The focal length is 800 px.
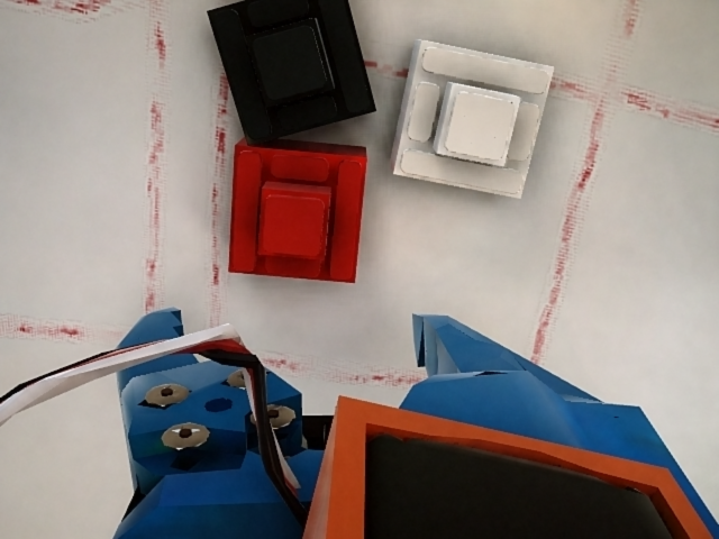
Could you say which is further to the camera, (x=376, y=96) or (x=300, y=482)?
(x=376, y=96)

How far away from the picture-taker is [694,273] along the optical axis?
8.70 inches

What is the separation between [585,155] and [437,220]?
4.3cm

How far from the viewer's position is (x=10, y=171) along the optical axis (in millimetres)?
212

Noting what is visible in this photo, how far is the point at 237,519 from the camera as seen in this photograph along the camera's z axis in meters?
0.077

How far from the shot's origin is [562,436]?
9.4cm

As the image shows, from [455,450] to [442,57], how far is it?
13.6 centimetres

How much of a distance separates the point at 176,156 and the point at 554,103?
10.0 centimetres

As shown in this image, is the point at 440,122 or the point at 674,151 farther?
the point at 674,151

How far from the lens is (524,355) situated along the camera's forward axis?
0.227m

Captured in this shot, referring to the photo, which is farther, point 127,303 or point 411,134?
point 127,303

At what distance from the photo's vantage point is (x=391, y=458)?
2.39 inches

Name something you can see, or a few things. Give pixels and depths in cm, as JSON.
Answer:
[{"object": "black block", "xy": [274, 88], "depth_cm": 17.6}, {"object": "red block", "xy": [303, 219], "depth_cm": 18.4}, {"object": "white block", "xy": [484, 116], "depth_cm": 17.8}]

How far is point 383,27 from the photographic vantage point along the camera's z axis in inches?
7.96

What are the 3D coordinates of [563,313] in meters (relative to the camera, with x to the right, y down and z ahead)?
(0.057, 0.012, 0.224)

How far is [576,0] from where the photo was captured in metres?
0.201

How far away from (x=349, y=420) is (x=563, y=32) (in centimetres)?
16.5

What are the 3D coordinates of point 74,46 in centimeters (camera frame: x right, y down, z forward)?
(-7.2, -5.7, 20.3)
